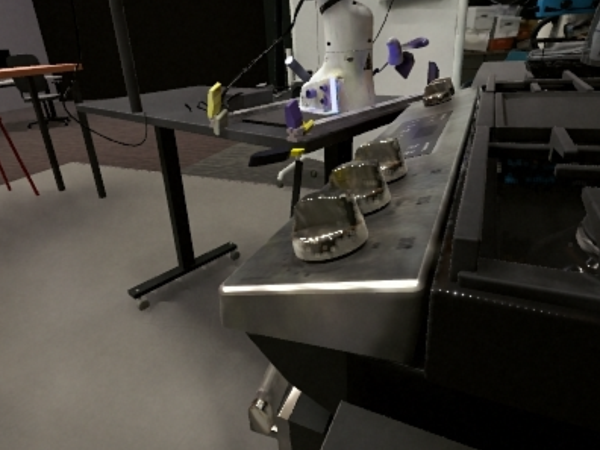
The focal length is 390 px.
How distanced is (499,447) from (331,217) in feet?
0.49

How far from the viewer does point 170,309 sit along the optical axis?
1.71 metres

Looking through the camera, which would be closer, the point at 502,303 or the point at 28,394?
the point at 502,303

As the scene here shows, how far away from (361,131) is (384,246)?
26.19 inches

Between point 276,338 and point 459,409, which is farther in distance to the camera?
point 276,338

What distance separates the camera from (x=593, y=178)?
0.26 meters

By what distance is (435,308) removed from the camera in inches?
7.73

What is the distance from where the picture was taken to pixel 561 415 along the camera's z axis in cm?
19.3

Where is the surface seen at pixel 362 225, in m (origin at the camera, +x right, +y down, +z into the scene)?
(0.039, -0.001, 0.252)

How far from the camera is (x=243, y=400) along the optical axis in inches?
50.57

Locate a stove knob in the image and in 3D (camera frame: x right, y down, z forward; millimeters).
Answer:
[315, 238], at (9, 8, 242)

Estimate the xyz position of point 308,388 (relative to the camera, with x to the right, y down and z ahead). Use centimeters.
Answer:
(0.5, 10.5, 26.3)

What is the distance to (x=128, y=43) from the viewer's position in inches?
42.14

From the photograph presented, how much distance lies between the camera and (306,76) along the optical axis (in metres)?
0.90

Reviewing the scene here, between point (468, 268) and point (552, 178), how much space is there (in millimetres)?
334

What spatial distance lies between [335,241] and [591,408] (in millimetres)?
138

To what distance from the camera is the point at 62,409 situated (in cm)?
126.8

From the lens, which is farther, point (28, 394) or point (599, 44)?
point (28, 394)
